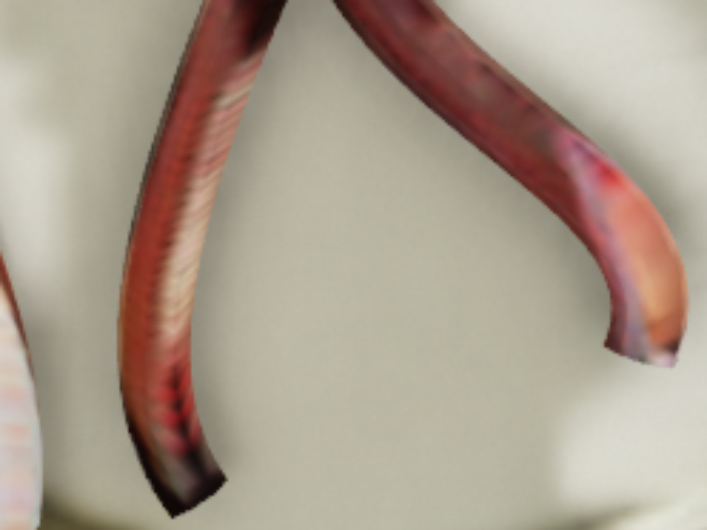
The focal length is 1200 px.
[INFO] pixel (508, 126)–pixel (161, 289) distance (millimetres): 56
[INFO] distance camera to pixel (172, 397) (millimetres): 181
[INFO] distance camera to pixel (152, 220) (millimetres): 176
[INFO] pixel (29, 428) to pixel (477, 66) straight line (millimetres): 87
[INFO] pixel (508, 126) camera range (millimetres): 169
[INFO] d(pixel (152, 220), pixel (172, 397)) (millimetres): 27
